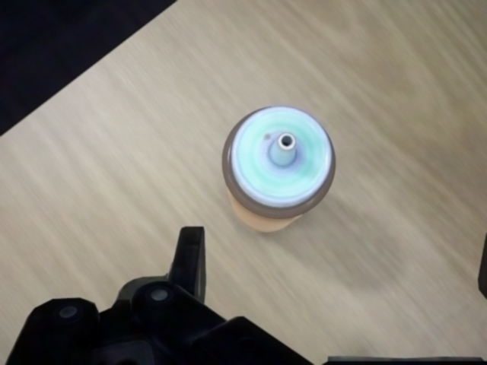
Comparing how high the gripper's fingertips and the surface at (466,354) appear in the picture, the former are higher.
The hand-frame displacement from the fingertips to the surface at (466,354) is 11.6 cm to the right, 14.6 cm down and 12.7 cm forward.
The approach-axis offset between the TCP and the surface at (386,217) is 16.7 cm.
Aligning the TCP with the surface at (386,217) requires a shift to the right.
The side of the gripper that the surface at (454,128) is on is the right.
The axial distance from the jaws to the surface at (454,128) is 19.6 cm.
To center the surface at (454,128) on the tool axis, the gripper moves 11.6 cm to the right and 1.1 cm down.
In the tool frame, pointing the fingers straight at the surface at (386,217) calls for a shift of 6.7 cm to the right and 6.6 cm down.
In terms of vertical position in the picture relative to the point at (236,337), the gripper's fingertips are further up.
